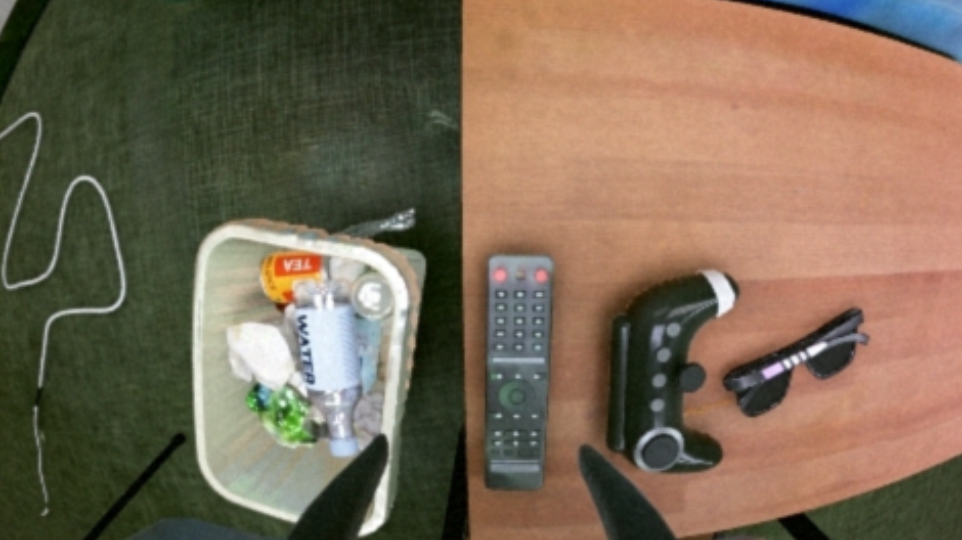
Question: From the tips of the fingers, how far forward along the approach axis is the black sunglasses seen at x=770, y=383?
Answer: 0.130 metres

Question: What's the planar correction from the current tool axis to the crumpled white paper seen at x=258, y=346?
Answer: Left: 0.250 metres; down: 0.042 metres

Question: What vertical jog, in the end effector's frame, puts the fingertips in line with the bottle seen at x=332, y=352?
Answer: Down: 0.042 metres

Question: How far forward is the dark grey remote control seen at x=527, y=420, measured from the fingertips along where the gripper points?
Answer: 0.117 metres

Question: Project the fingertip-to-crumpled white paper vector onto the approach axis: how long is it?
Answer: 0.264 metres

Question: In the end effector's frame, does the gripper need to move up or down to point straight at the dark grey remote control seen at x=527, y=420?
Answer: Down

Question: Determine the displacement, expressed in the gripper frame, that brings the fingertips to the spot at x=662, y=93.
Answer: Right: 0.126 metres; up: 0.190 metres; forward: 0.134 metres

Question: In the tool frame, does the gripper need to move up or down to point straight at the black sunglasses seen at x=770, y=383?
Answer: Down

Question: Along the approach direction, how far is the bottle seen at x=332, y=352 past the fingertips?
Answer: 0.262 metres

